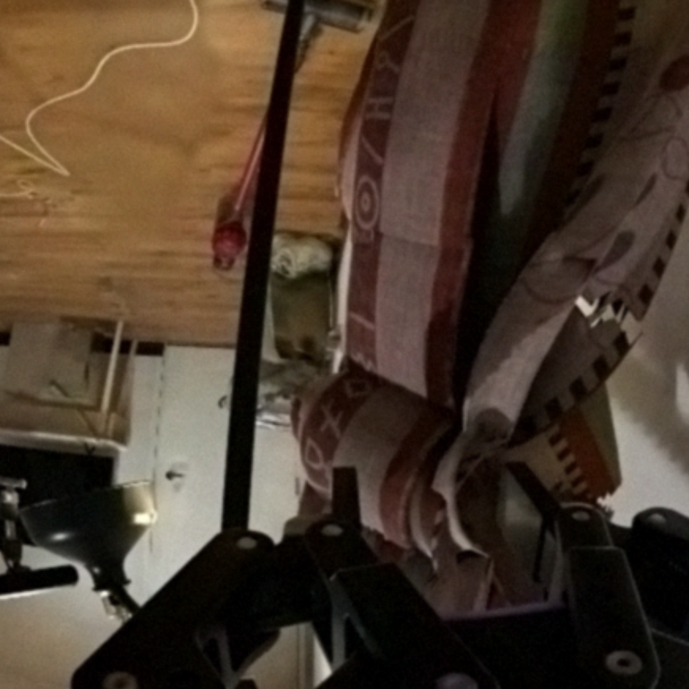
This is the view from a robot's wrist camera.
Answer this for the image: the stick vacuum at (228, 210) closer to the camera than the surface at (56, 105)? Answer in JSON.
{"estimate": false}
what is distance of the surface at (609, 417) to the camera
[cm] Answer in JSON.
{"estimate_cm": 20.5}
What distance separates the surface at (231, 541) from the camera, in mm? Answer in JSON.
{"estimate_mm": 111}
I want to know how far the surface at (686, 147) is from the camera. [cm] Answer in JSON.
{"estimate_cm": 15.6}
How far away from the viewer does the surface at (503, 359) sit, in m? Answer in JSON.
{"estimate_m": 0.148}
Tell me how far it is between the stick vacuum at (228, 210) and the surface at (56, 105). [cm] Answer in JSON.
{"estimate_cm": 68.6}
